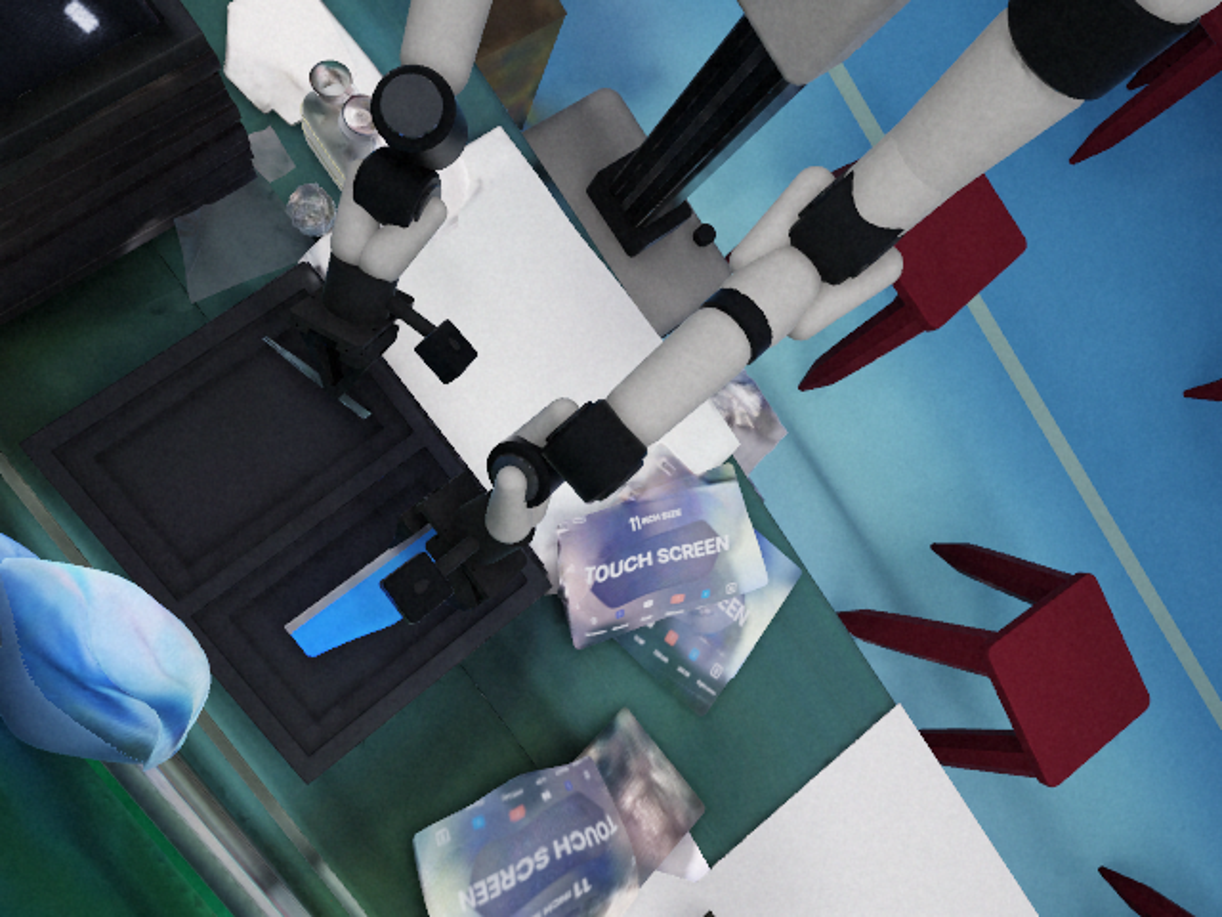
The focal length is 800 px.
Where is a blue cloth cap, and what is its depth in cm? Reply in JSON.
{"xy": [90, 669], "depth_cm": 51.7}
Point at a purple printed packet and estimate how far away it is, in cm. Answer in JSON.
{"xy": [676, 533], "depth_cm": 94.0}
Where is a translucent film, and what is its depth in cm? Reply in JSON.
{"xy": [212, 239], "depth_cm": 80.9}
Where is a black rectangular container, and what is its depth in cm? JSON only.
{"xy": [84, 94], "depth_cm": 57.4}
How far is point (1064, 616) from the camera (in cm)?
149.8
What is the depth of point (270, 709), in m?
0.749
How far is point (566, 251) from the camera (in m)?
0.931
